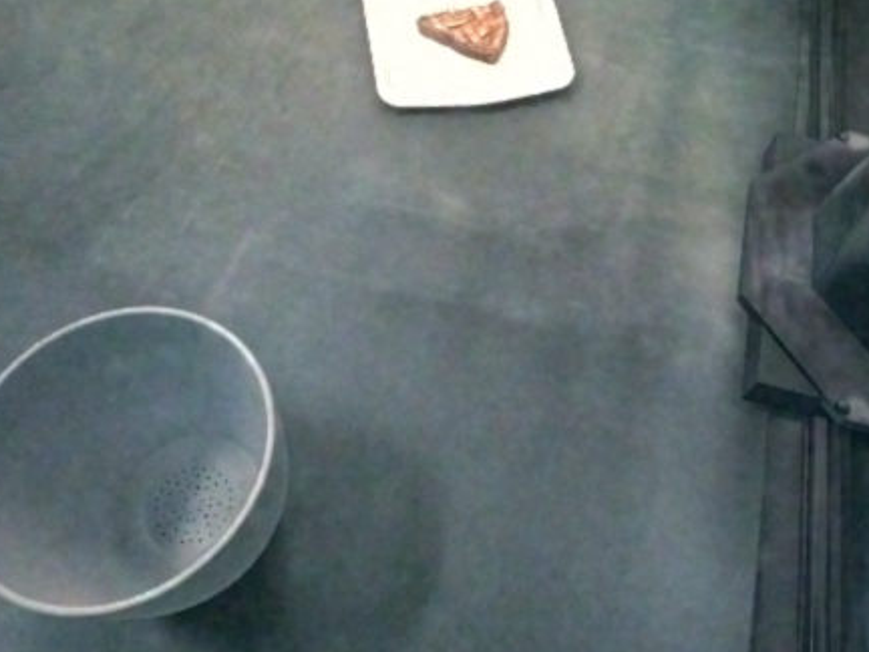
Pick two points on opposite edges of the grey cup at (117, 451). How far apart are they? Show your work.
Actual size ≈ 12.7 cm
Opposite edges: (117, 309), (117, 619)
Size in the image = 619 − 309 = 310 px
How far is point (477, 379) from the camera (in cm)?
44.2
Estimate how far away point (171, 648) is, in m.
0.360
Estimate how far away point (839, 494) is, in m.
0.401
